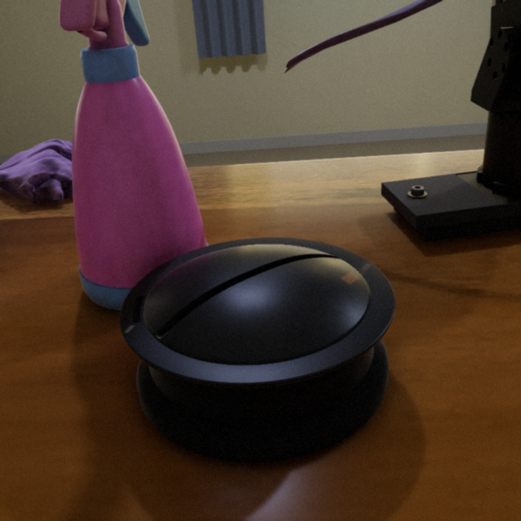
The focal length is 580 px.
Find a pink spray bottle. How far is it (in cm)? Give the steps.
Position in the image: (157, 199)
Edge pixels: (73, 198), (191, 185)
Apparent size = √((191 − 73)² + (198 − 185)²) = 119 px
Real size ≈ 7.4 cm
Distance = focal length × real size ÷ apparent size = 580 × 7.4 ÷ 119 = 36.1 cm
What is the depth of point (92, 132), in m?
0.334
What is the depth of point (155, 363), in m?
0.245
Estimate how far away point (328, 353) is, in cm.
24.3
